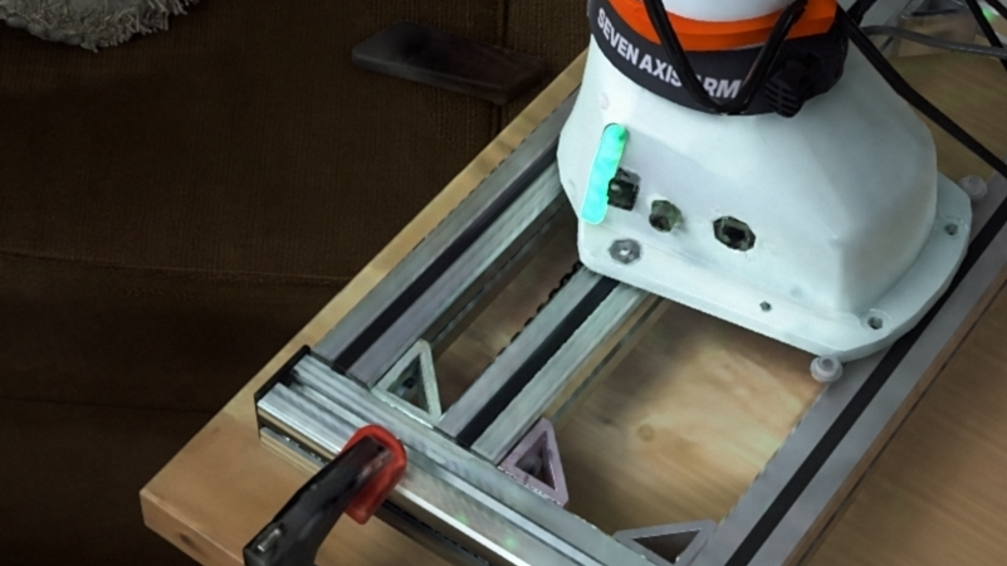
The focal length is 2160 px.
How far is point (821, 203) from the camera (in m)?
1.057
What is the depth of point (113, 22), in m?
1.588
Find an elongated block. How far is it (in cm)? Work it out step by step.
Pixel: (479, 66)
Edge pixels: (367, 39), (536, 85)
Span in pixels = √((536 - 367)² + (85 - 39)²) = 175 px
Physical span ≈ 13.1 cm
Depth = focal length · physical span / span in pixels = 2160 · 13.1 / 175 = 161.7 cm
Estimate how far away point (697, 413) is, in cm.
110.5
